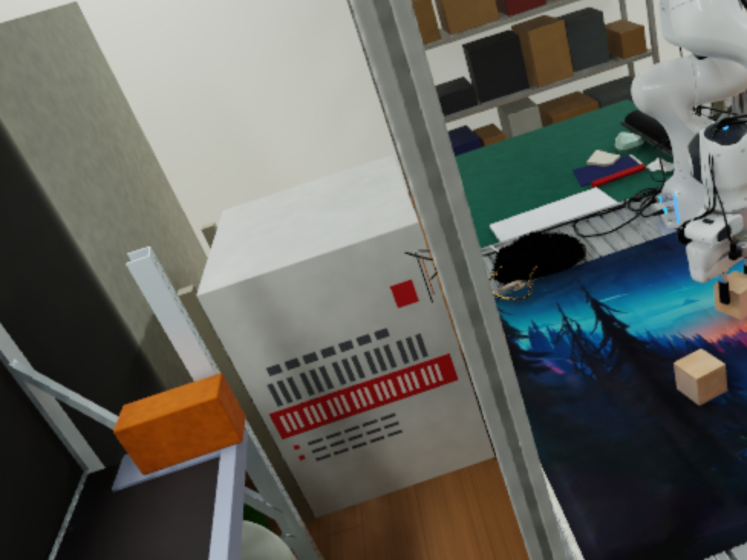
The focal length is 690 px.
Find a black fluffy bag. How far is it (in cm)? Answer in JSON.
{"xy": [565, 251], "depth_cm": 161.8}
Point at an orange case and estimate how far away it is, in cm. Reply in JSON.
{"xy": [202, 415], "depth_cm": 147.2}
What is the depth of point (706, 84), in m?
1.470
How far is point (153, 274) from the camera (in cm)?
141.6
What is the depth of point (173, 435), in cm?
148.3
